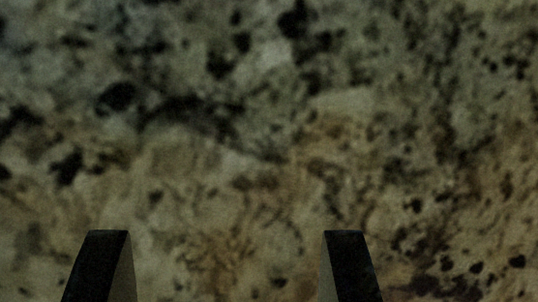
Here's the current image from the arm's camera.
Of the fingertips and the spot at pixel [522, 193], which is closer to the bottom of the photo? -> The fingertips.
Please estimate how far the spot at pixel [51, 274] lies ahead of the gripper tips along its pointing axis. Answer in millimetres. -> 52mm.
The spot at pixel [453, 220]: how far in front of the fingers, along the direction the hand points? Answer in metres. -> 0.081m.
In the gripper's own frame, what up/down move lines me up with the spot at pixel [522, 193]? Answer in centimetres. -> Down: 3.5cm.
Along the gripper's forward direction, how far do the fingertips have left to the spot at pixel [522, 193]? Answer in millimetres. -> 87mm.
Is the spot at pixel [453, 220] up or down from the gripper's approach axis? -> Down.
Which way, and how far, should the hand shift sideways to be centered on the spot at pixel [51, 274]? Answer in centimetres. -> Left: 5.2cm.
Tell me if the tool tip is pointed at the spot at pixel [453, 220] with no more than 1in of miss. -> No.
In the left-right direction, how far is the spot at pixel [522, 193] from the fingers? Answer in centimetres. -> Right: 9.8cm.
